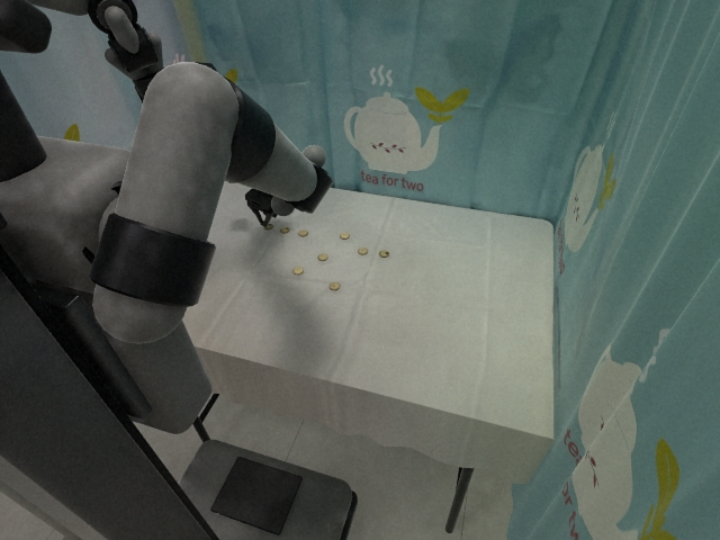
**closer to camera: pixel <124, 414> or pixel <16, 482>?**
Pixel <16, 482>

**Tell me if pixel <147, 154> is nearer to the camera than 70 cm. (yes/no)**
Yes

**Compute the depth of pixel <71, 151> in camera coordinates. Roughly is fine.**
43 cm

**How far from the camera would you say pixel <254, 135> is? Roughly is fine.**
42 cm

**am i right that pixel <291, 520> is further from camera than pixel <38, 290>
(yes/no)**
Yes

